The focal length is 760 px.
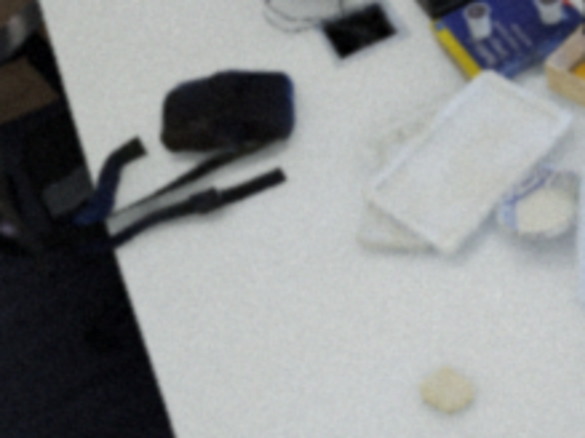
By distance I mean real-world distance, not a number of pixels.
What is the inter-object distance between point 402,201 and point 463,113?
203 mm

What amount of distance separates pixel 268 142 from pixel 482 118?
0.400 m

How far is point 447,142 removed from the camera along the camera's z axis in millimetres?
1294

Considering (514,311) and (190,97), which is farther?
(190,97)

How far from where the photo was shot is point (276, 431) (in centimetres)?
113.2

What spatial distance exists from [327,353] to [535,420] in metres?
0.340

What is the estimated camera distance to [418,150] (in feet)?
4.278

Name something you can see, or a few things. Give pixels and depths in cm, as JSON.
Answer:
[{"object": "wooden box", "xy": [567, 62], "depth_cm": 133.2}, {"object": "black bag", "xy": [255, 105], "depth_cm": 149.5}, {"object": "white plastic lid", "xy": [500, 113], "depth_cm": 129.2}]

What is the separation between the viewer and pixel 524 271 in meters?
1.135

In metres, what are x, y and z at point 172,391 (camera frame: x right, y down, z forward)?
(-0.173, 0.268, 1.242)

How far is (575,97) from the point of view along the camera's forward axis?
50.60 inches

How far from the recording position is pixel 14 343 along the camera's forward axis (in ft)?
8.125

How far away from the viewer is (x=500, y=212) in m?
1.170

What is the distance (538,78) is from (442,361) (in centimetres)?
58.4

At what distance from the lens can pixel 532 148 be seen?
122.2 cm

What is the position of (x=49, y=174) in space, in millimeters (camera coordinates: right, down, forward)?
(-555, -96, 2082)
